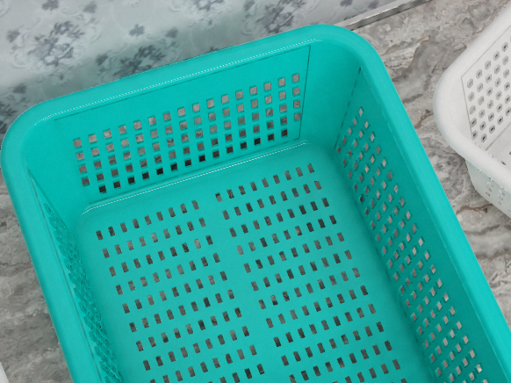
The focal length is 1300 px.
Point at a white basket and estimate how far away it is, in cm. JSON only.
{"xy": [457, 90], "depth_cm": 89.9}
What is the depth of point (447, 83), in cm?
88.5
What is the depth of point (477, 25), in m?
1.04
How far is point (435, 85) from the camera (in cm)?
101.2
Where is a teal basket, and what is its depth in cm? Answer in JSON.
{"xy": [35, 171], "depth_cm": 86.1}
